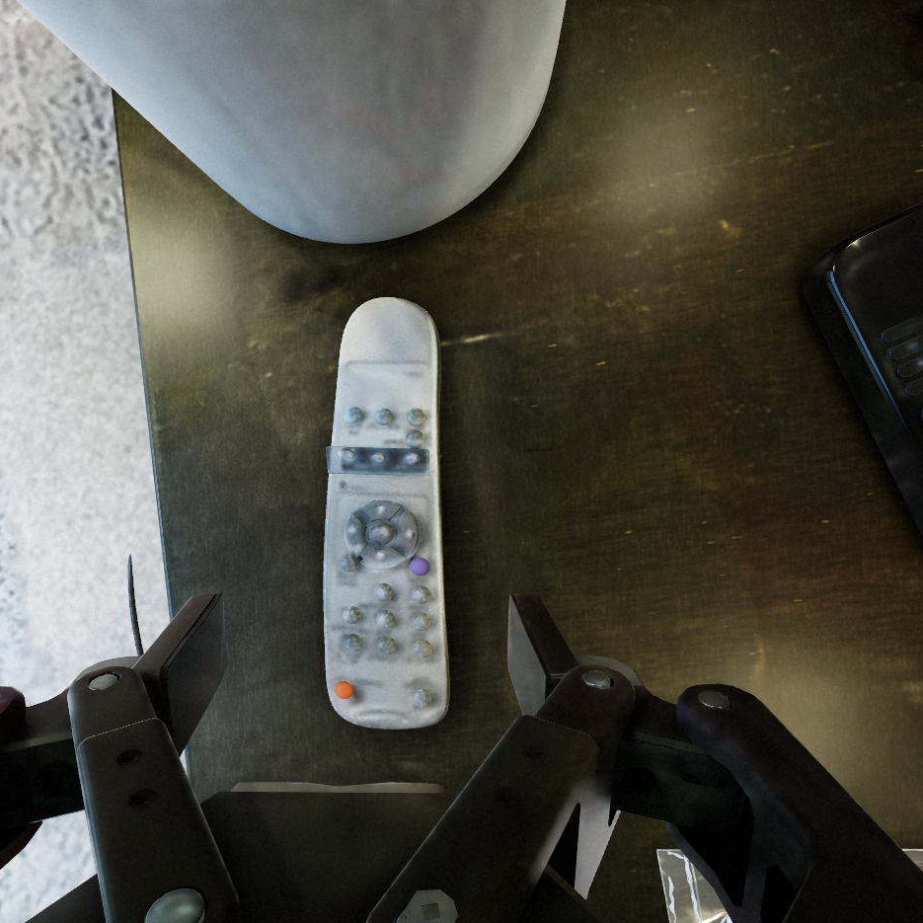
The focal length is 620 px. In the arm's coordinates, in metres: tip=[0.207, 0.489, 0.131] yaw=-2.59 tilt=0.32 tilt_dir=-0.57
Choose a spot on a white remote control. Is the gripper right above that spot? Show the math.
White remote control: at (366, 668)
Going straight down, the gripper lands at: (407, 581)
Gap right in the image ≈ -0.016 m
Gap up in the image ≈ -0.034 m
Image right, in the arm's axes = (cos(yaw), sin(yaw)) = (cos(-2.59), sin(-2.59)) = (-0.852, -0.524)
Image up, in the arm's axes = (-sin(yaw), cos(yaw)) = (0.524, -0.852)
Move = gap right × image right + gap up × image up = -0.016 × (-0.852, -0.524) + (-0.034) × (0.524, -0.852) = (-0.004, 0.037) m
New position = tip + move = (0.207, 0.489) + (-0.004, 0.037) = (0.203, 0.526) m
Distance to move = √((-0.004)² + 0.037²) = 0.037 m
Lined up (within 0.02 m)? 0.037 ≥ 0.02, so no
